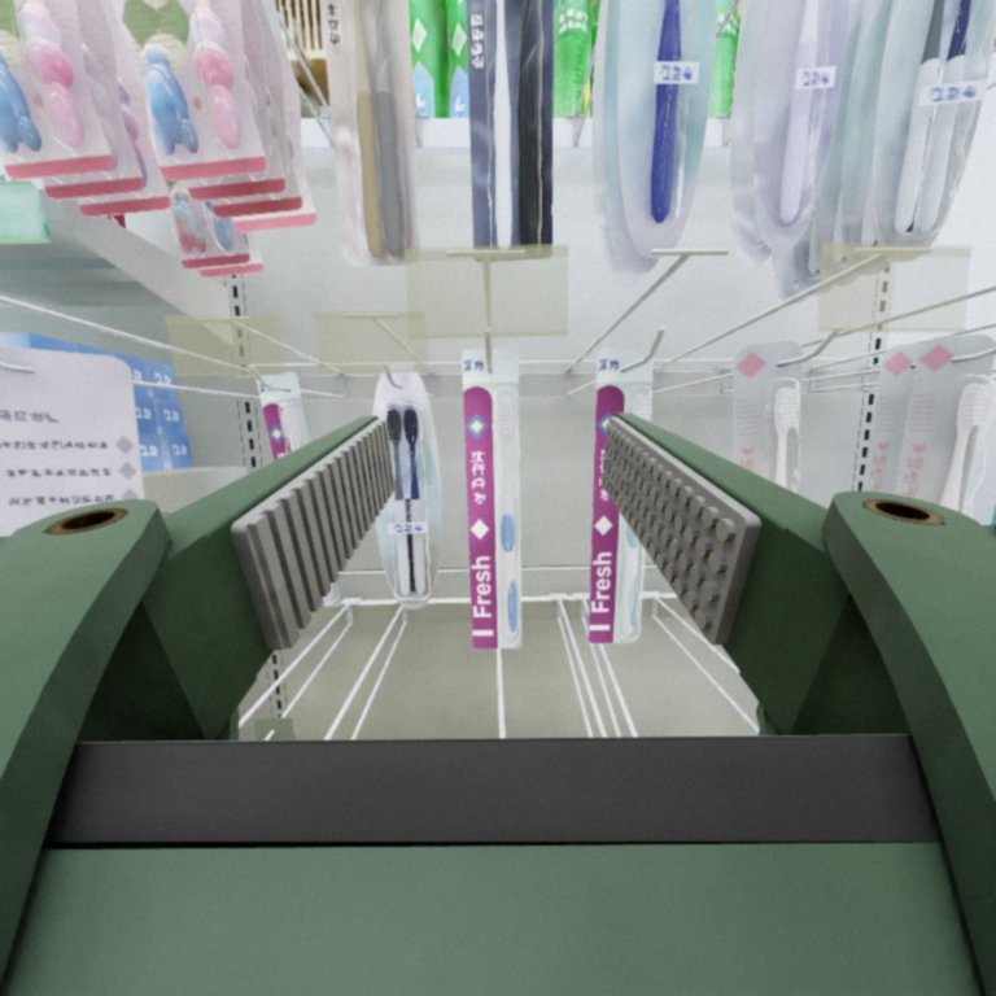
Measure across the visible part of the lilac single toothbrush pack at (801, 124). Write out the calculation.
Actual span ≈ 5.3 cm
Opposite edges: (755, 119), (834, 128)
Span in pixels = sqrt((834 - 755)^2 + (128 - 119)^2) = 80 px
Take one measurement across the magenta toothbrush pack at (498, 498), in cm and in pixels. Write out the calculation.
Actual span ≈ 4.4 cm
Opposite edges: (465, 499), (521, 498)
Span in pixels = sqrt((521 - 465)^2 + (499 - 498)^2) = 56 px
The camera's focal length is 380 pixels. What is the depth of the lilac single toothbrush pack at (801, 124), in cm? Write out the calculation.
Depth = focal length * actual span / span in pixels = 380 * 5.3 / 80 = 25.2 cm
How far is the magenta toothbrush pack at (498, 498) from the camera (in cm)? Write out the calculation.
Depth = focal length * actual span / span in pixels = 380 * 4.4 / 56 = 29.9 cm
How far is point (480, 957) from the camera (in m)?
0.01
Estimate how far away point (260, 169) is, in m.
0.27
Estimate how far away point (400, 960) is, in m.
0.01
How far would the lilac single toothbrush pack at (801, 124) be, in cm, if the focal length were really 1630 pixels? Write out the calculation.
Depth = focal length * actual span / span in pixels = 1630 * 5.3 / 80 = 108.0 cm
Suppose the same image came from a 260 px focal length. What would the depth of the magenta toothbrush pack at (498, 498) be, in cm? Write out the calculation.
Depth = focal length * actual span / span in pixels = 260 * 4.4 / 56 = 20.4 cm
